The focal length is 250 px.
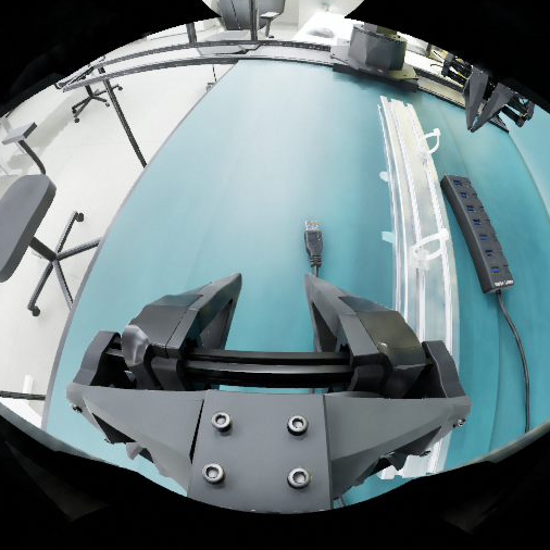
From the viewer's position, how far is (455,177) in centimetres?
26.5

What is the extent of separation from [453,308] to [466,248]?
0.111 metres

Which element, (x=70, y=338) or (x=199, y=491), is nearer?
(x=199, y=491)

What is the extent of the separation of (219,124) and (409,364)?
380 mm

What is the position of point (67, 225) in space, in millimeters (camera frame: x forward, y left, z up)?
(1021, 1103, 254)

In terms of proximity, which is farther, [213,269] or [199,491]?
[213,269]

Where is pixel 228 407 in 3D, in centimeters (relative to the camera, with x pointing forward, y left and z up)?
(5.2, 1.0, -3.0)

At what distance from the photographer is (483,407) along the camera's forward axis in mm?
174

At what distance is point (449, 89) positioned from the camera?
0.455 metres

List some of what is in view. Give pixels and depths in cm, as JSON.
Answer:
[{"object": "black usb hub", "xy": [473, 221], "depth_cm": 24.1}, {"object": "black usb plug", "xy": [313, 239], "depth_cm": 23.6}]

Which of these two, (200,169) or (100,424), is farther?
(200,169)

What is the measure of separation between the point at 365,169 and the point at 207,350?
29.1cm

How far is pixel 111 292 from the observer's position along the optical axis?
224 millimetres

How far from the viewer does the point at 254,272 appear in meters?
0.233

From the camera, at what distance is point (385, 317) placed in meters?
0.091

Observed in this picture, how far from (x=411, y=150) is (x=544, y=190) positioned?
373 millimetres

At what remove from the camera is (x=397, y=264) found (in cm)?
22.4

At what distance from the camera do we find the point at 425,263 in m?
0.200
